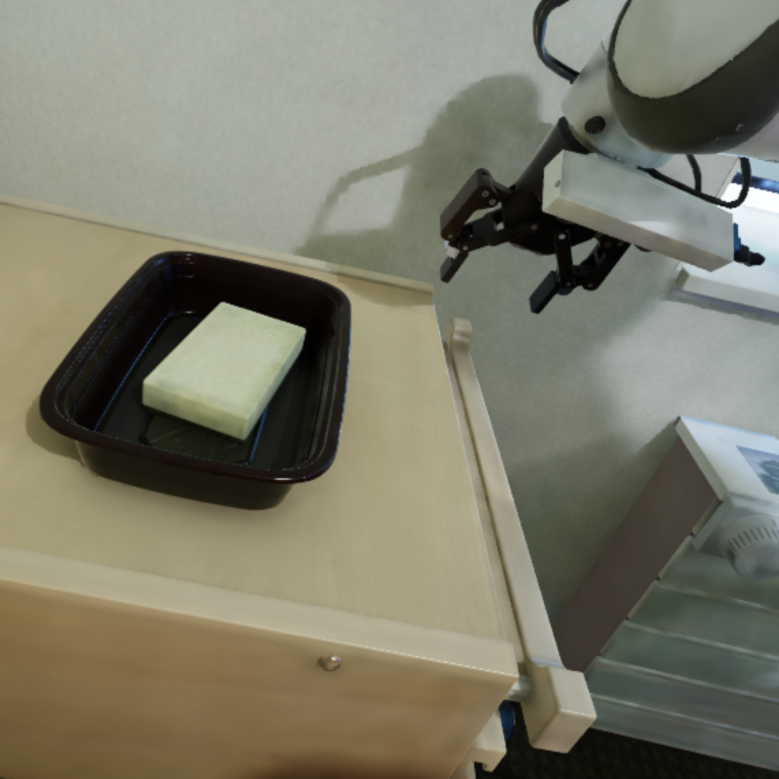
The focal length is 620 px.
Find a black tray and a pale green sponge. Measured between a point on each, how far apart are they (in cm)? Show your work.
Black tray: at (133, 336), depth ≈ 40.3 cm
Pale green sponge: at (260, 349), depth ≈ 40.6 cm
Gap in the image plane ≈ 8.2 cm
Depth gap = 40.6 - 40.3 = 0.3 cm
Straight-line distance = √(gap in the image plane² + depth gap²) = √(8.2² + 0.3²) = 8.2 cm
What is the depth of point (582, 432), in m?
0.769
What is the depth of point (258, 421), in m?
0.379
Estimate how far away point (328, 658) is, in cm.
27.0
